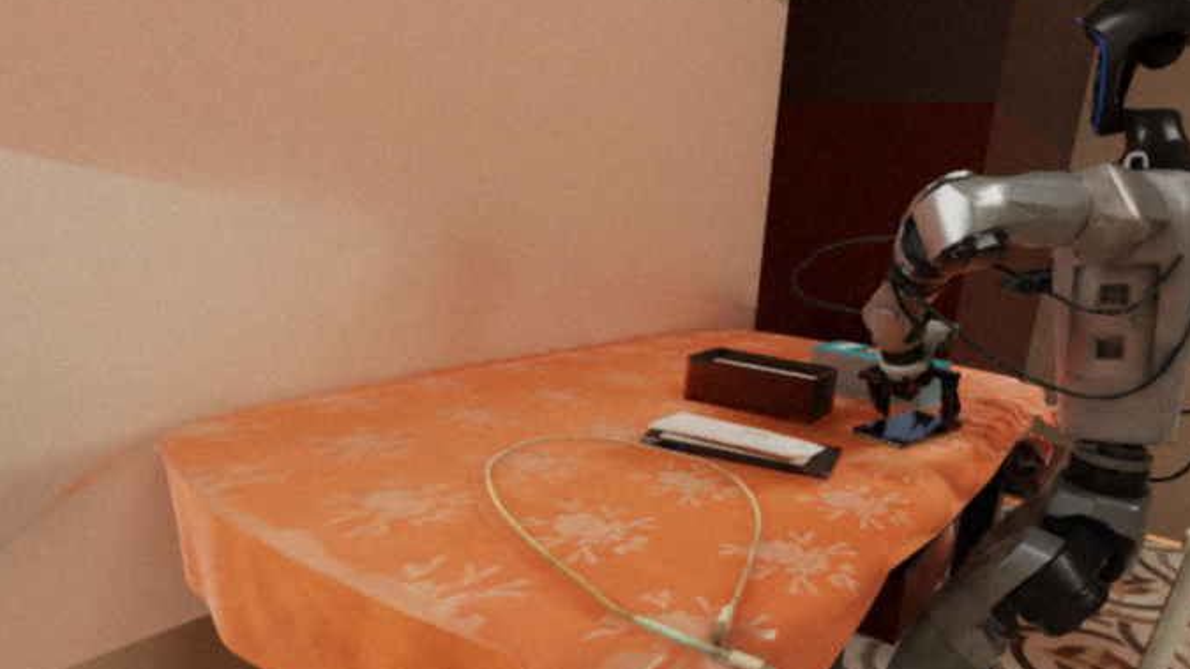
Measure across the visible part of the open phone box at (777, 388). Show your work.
True size ≈ 20.0 cm
Opposite edges: (685, 372), (833, 398)
Size in pixels = sqrt((833 - 685)^2 + (398 - 372)^2) = 150 px
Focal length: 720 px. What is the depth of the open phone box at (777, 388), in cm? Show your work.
Distance = focal length * true size / size in pixels = 720 * 20.0 / 150 = 96.0 cm
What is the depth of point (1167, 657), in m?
0.958
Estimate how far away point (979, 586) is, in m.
0.821
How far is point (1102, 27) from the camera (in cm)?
73.0
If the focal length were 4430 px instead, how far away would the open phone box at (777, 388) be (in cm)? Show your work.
Distance = focal length * true size / size in pixels = 4430 * 20.0 / 150 = 590.7 cm
